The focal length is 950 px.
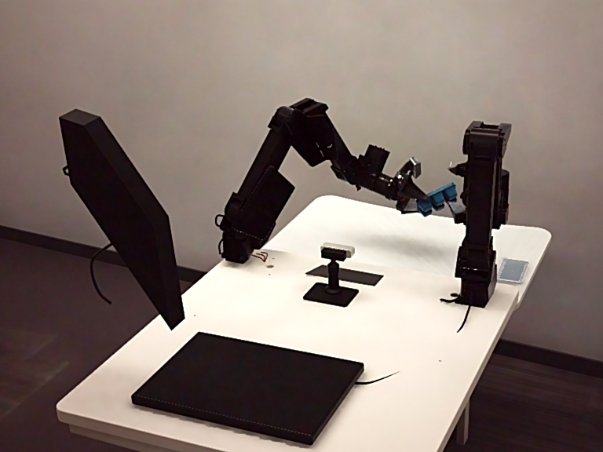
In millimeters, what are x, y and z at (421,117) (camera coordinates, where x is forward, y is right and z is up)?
(2983, 374, 340)

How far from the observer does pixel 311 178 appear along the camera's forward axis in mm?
3276

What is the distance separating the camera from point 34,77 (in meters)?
3.683

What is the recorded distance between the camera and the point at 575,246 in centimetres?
292.2

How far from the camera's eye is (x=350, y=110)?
10.142 feet

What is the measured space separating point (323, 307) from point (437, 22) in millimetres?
1100

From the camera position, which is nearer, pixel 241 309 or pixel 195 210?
pixel 241 309

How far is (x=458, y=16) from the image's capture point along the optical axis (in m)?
2.791

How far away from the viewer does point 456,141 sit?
2.962 m

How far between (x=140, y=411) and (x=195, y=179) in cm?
179.1

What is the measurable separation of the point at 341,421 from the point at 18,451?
148.2 centimetres

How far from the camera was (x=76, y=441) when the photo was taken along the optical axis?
9.492 ft

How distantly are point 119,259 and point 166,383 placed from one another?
2.082 metres

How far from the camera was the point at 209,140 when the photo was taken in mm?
3415

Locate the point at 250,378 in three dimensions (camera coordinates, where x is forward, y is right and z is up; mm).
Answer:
(1851, -100, -296)

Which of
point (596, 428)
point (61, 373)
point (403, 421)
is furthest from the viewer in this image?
point (61, 373)

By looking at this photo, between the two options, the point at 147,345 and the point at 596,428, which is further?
the point at 596,428
